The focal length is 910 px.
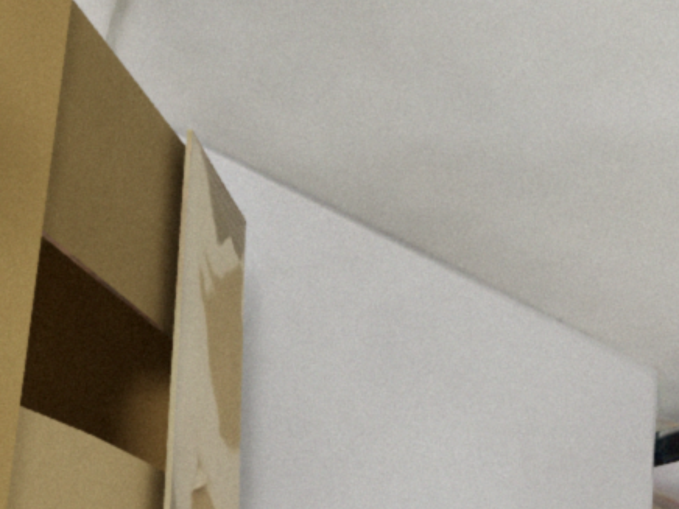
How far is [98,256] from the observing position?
0.398 meters

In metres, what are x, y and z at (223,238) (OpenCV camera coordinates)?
(-0.070, -0.009, 0.541)

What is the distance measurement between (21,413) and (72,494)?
0.155ft

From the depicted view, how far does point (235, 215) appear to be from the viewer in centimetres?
57.4

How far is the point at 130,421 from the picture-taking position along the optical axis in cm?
55.9

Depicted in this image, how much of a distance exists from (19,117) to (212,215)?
18.6 centimetres

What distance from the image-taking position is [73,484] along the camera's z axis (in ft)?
1.164

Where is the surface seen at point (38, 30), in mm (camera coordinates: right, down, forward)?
(-123, -91, 365)

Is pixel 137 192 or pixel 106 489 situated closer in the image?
pixel 106 489

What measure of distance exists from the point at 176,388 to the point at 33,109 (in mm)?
152

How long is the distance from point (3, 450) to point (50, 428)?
3.7cm

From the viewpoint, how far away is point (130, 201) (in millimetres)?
435

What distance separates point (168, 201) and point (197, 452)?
0.433ft

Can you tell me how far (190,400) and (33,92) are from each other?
17.5 cm

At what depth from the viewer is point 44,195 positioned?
35.1cm

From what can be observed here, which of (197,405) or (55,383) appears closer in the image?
(197,405)

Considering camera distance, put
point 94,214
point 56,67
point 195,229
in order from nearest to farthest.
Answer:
point 56,67 < point 94,214 < point 195,229

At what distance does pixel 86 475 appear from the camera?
36.5 cm

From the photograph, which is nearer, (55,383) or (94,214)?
(94,214)

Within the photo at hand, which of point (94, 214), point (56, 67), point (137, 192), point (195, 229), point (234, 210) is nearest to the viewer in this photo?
point (56, 67)

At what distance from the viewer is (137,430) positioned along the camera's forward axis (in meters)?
0.555

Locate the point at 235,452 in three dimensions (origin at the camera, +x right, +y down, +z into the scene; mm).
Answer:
(-60, 115, 526)

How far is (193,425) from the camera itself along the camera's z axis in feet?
1.495
